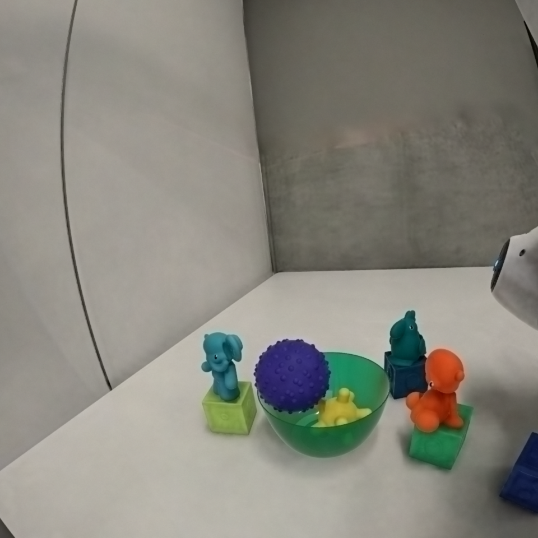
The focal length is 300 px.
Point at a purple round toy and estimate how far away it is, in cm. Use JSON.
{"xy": [293, 381], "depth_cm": 28.2}
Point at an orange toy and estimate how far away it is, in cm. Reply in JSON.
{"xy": [426, 408], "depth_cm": 26.0}
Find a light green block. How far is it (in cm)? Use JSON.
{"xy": [245, 410], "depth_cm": 35.6}
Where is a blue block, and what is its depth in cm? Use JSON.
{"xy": [531, 469], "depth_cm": 16.3}
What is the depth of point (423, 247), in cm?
109.6
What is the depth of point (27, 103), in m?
0.28
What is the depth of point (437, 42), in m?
0.87
